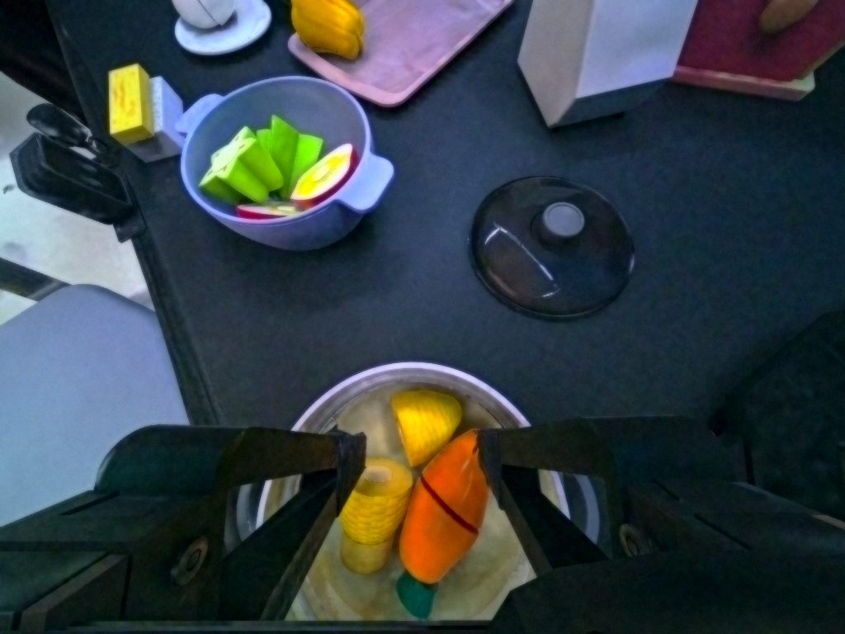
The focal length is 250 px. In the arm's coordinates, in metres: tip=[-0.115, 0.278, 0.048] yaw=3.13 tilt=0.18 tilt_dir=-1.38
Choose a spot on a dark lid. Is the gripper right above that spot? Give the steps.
Dark lid: at (535, 237)
Going straight down, the gripper lands at: (420, 433)
Offset right in the image: about 0.081 m
Offset up in the image: about 0.124 m
Image right, in the arm's axes = (cos(yaw), sin(yaw)) = (cos(3.13), sin(3.13)) = (-1.000, 0.012)
Image up, in the arm's axes = (-sin(yaw), cos(yaw)) = (-0.012, -1.000)
Move = offset right * image right + offset up * image up = 0.081 * (-1.000, 0.012) + 0.124 * (-0.012, -1.000) = (-0.082, -0.123) m
Target = tip + move = (-0.115, 0.278) + (-0.082, -0.123) = (-0.197, 0.155) m
Length of the move = sqrt((-0.082)^2 + (-0.123)^2) = 0.148 m
Lined up (within 0.02 m)? 0.148 >= 0.02, so no
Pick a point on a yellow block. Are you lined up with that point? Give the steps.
Yellow block: at (124, 109)
Going straight down, the gripper lands at: (420, 433)
Offset right in the image: about -0.241 m
Offset up in the image: about 0.240 m
Image right, in the arm's axes = (cos(yaw), sin(yaw)) = (cos(3.13), sin(3.13)) = (-1.000, 0.012)
Image up, in the arm's axes = (-sin(yaw), cos(yaw)) = (-0.012, -1.000)
Move = offset right * image right + offset up * image up = -0.241 * (-1.000, 0.012) + 0.240 * (-0.012, -1.000) = (0.238, -0.243) m
Target = tip + move = (-0.115, 0.278) + (0.238, -0.243) = (0.123, 0.035) m
Length of the move = sqrt(0.238^2 + (-0.243)^2) = 0.340 m
Lined up (within 0.02 m)? 0.340 >= 0.02, so no
